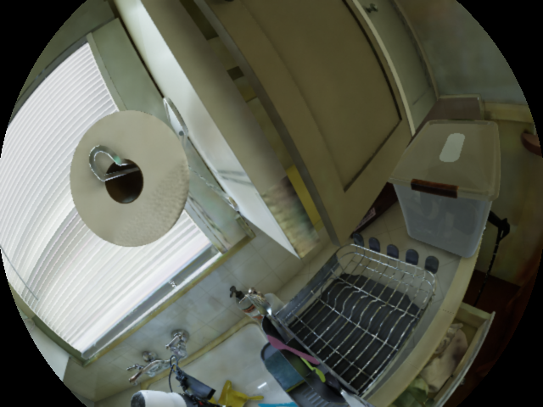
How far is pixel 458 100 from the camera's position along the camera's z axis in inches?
18.54

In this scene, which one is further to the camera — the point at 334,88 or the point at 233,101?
the point at 334,88

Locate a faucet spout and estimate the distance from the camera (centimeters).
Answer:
(153, 365), 38.4 centimeters

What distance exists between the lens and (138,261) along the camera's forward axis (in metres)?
0.445

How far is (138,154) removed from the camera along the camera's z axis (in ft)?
0.458

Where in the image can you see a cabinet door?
[321,95]

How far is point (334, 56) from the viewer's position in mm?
232

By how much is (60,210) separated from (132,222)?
1.635ft

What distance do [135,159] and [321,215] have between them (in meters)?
0.234

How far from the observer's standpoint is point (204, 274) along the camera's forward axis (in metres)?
0.539

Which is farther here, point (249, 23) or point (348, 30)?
point (348, 30)

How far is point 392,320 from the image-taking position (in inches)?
13.58

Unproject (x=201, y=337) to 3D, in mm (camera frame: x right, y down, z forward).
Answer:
(-270, 519, 569)

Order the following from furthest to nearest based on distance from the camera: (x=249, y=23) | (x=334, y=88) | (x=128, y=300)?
1. (x=128, y=300)
2. (x=334, y=88)
3. (x=249, y=23)

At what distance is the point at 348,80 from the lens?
25.3 cm

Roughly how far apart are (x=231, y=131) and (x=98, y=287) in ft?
2.106

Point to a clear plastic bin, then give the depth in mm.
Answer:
(449, 193), 282 mm

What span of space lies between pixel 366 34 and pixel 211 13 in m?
0.369

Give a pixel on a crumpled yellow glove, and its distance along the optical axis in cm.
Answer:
(227, 394), 43.7 cm

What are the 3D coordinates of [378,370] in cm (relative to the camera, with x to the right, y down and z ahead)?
(24.1, 37.4, 25.8)

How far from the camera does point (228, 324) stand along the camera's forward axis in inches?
24.08

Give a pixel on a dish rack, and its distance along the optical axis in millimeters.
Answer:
(373, 320), 375 millimeters
